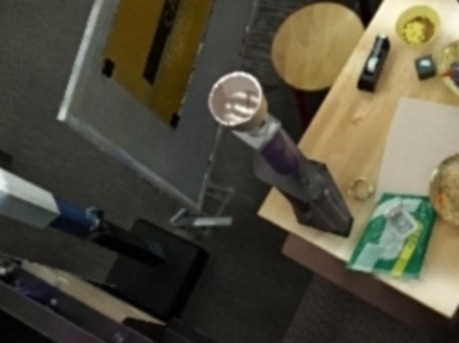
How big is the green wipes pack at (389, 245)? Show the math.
Physical size ≈ 22.6 cm
Opposite edges: (381, 274), (405, 194)
Size in pixels = √((405 − 381)² + (274 − 194)²) = 84 px
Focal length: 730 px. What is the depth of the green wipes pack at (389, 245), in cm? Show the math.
Distance from the camera = focal length × physical size ÷ size in pixels = 730 × 22.6 ÷ 84 = 196.4 cm
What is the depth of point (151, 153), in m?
2.553
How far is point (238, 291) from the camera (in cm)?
314.3
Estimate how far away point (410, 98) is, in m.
2.056
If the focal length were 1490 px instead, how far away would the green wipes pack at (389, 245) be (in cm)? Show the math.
Distance from the camera = focal length × physical size ÷ size in pixels = 1490 × 22.6 ÷ 84 = 400.9 cm
